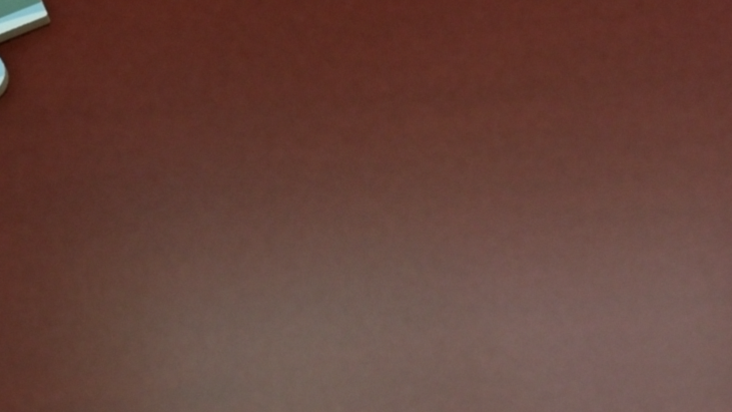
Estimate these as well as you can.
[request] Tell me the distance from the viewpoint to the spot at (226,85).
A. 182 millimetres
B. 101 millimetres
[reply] A. 182 millimetres
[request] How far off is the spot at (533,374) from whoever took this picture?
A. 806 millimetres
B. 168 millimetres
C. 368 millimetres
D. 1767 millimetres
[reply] B. 168 millimetres
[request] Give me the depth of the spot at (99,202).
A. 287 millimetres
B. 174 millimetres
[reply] B. 174 millimetres
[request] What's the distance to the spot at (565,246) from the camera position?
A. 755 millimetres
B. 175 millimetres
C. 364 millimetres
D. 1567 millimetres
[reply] B. 175 millimetres
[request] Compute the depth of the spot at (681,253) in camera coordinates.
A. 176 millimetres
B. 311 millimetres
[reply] A. 176 millimetres
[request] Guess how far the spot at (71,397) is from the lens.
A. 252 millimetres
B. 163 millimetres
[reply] B. 163 millimetres
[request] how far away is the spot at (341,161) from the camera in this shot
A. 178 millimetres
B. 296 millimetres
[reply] A. 178 millimetres
